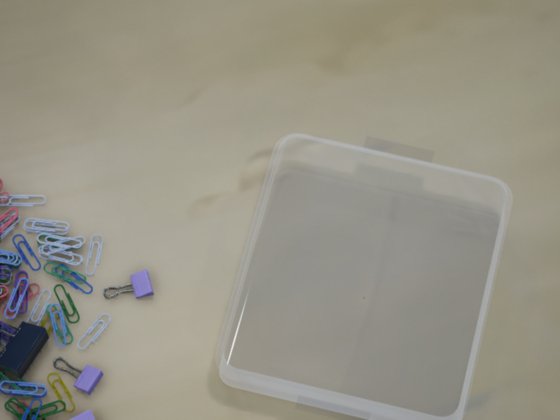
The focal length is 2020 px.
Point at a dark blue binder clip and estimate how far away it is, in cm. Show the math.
Position in the image: (25, 336)
Endpoints: (2, 367), (31, 323)
Size in pixels = √((31 - 2)² + (367 - 323)²) = 53 px
True size ≈ 3.3 cm
Depth = focal length · true size / size in pixels = 2020 · 3.3 / 53 = 125.8 cm
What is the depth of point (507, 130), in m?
1.316
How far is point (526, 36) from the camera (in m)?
1.348
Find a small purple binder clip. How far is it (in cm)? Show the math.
Position in the image: (137, 278)
Endpoints: (103, 294), (150, 281)
Size in pixels = √((150 - 103)² + (294 - 281)²) = 49 px
True size ≈ 3.0 cm
Depth = focal length · true size / size in pixels = 2020 · 3.0 / 49 = 123.7 cm
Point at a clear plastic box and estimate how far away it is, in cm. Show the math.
Position in the image: (285, 308)
Endpoints: (244, 253), (489, 308)
Size in pixels = √((489 - 244)² + (308 - 253)²) = 251 px
True size ≈ 16.2 cm
Depth = focal length · true size / size in pixels = 2020 · 16.2 / 251 = 130.4 cm
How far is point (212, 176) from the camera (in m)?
1.298
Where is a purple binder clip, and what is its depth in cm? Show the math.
Position in the image: (89, 372)
Endpoints: (54, 359), (97, 384)
Size in pixels = √((97 - 54)² + (384 - 359)²) = 50 px
True size ≈ 3.1 cm
Depth = focal length · true size / size in pixels = 2020 · 3.1 / 50 = 125.2 cm
